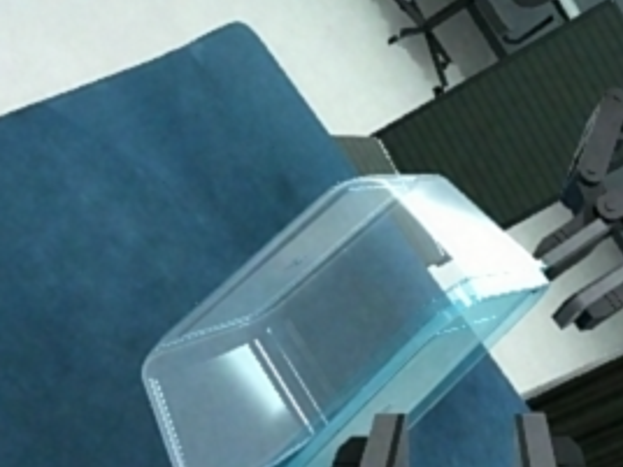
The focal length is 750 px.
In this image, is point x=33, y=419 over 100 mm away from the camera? Yes
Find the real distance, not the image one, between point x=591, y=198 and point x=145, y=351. Roughly 18.8 cm in a straight line.
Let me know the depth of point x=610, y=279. Around 28.0 cm.
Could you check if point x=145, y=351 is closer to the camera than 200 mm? No
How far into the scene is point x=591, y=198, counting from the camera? Its depth is about 30.3 cm.
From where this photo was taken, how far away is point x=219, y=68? The depth is 45.1 cm.
